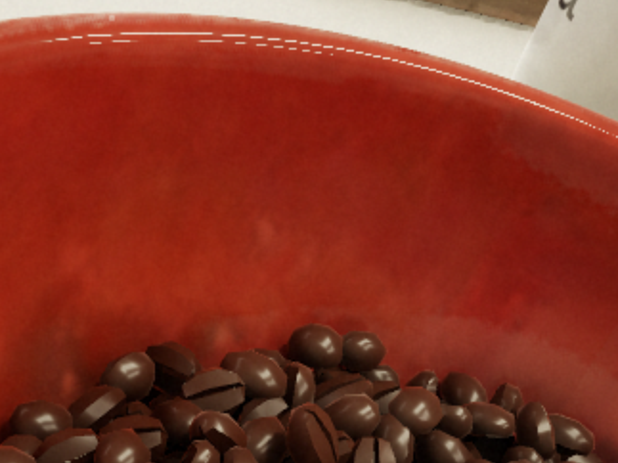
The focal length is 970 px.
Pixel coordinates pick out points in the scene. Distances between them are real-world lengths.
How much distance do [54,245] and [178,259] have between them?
2.0 cm

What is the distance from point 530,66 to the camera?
0.224 m

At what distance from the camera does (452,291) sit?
15.1 cm

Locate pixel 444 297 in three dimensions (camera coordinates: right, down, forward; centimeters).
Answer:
(2.1, 1.0, 15.1)

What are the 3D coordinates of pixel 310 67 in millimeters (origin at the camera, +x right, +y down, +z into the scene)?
(0, -22, 134)

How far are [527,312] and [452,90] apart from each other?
0.037 meters

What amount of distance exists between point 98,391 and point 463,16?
23.9 centimetres

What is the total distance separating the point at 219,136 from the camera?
0.133 meters

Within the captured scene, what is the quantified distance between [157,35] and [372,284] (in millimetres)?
51

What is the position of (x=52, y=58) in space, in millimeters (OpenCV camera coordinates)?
(-29, -20, 113)

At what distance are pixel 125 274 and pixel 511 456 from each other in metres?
0.060

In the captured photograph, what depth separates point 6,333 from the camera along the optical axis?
0.396ft

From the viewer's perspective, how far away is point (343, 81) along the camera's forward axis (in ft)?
0.448

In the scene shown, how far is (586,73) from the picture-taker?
0.671 feet

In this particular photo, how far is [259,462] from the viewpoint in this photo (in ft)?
0.394

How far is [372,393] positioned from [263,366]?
0.017 m

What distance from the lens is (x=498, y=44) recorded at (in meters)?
0.318

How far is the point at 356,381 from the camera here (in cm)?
13.8
